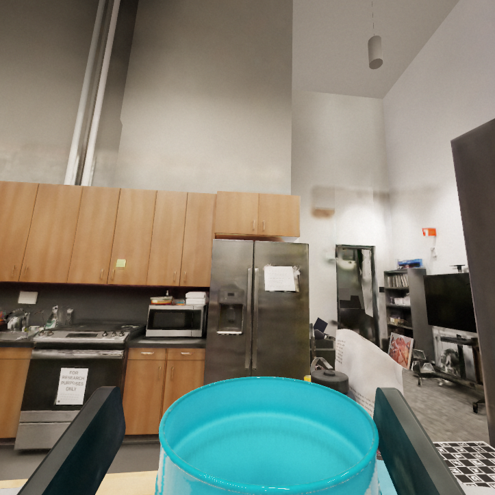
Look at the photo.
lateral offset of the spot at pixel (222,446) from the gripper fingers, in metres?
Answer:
left: 0.013
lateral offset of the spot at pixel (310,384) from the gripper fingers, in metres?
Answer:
right: 0.027
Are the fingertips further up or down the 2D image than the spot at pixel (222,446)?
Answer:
up
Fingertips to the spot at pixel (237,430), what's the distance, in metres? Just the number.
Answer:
0.040
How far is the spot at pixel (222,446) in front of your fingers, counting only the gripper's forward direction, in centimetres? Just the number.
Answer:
0.5
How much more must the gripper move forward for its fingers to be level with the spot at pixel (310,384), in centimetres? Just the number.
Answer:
1.6
